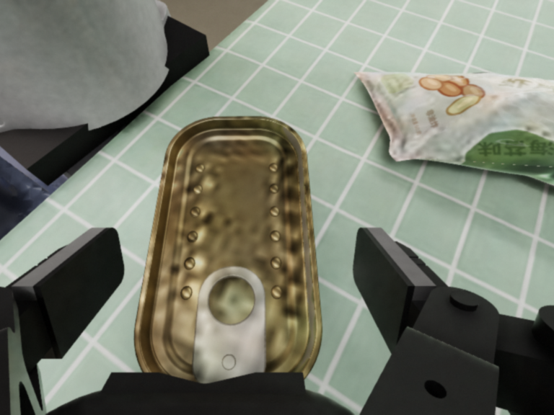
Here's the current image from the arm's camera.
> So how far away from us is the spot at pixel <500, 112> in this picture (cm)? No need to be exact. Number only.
18
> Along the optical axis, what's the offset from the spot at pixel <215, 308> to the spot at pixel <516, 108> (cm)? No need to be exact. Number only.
9
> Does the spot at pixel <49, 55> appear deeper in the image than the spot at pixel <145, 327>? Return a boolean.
True
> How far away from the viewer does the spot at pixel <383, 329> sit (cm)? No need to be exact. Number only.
8
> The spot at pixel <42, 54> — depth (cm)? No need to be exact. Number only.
16
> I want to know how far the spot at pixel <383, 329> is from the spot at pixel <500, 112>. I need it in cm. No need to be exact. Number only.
16
